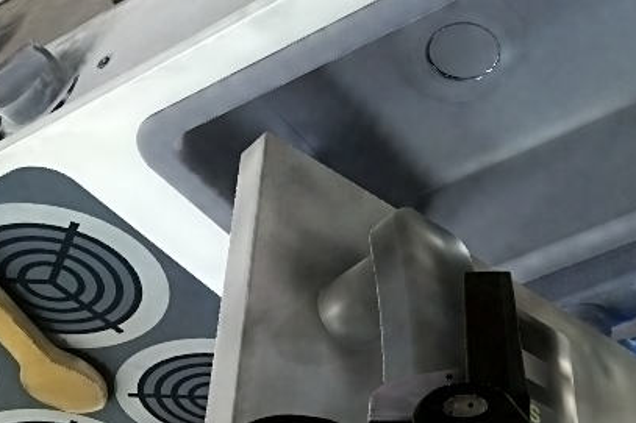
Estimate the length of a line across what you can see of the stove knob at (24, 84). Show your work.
Actual size ≈ 3.2 cm
Edge pixels: (1, 61), (48, 107)
Size in the image = sqrt((48 - 1)^2 + (107 - 61)^2) = 66 px
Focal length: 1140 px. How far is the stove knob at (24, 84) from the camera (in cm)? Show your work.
Distance = focal length * actual size / size in the image = 1140 * 3.2 / 66 = 55.3 cm
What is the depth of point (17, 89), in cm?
55.1
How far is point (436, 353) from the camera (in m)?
0.174
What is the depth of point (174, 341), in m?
0.627
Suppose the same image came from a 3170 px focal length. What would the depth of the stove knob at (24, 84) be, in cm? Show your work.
Distance = focal length * actual size / size in the image = 3170 * 3.2 / 66 = 153.7 cm
